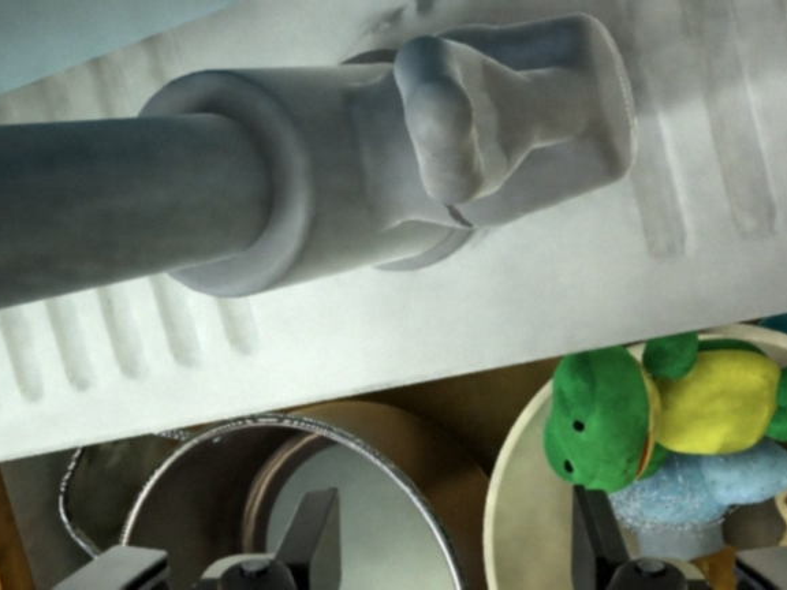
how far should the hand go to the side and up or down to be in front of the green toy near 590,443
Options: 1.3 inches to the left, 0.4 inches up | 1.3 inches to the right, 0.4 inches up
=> 1.3 inches to the right, 0.4 inches up
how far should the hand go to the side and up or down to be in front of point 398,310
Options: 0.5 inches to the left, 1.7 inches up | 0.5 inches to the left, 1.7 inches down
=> 0.5 inches to the left, 1.7 inches up
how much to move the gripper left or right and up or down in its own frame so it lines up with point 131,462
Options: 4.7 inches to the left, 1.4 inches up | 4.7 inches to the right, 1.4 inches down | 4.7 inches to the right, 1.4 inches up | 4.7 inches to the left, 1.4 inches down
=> 4.7 inches to the left, 1.4 inches down
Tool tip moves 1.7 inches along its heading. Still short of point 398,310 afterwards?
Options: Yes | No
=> No
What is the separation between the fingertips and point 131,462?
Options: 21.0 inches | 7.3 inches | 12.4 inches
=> 7.3 inches
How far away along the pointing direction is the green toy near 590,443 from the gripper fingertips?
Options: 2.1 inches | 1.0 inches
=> 1.0 inches
